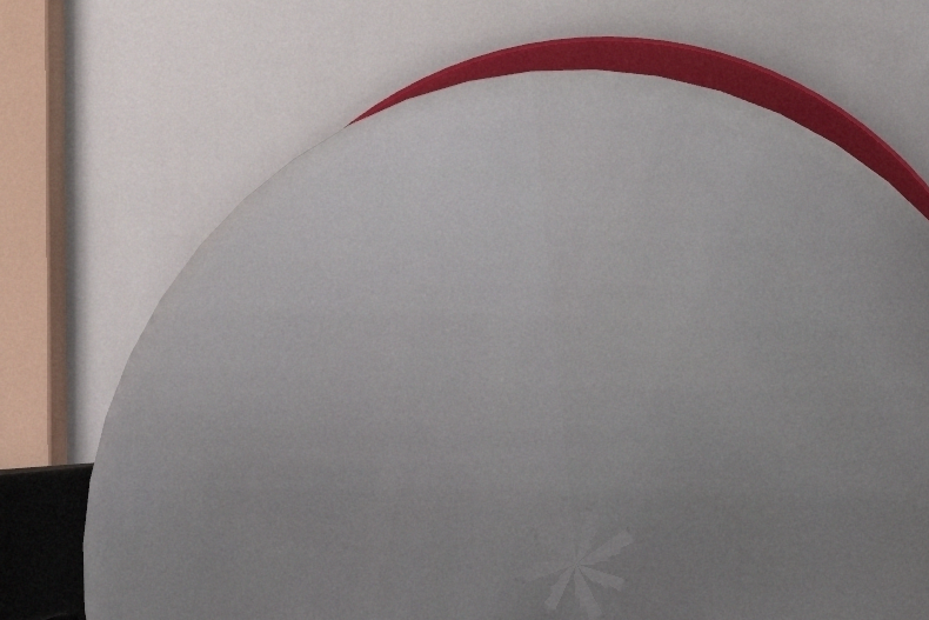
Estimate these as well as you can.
For the TCP to aim directly at the point at (41, 173), the required in-plane correction is 64 millimeters to the left and 24 millimeters up.
The camera is separated from the point at (41, 173) by 123 millimeters.
Measured in the wrist cam image, the point at (13, 345)'s vertical distance from the end effector's aim line is 7 millimeters up.
The three-part move needed to put the fingertips on the point at (15, 231) is 67 millimeters to the left, 18 millimeters up and 34 millimeters forward.
The left-right offset of the point at (13, 345) with respect to the end effector is 67 millimeters to the left.
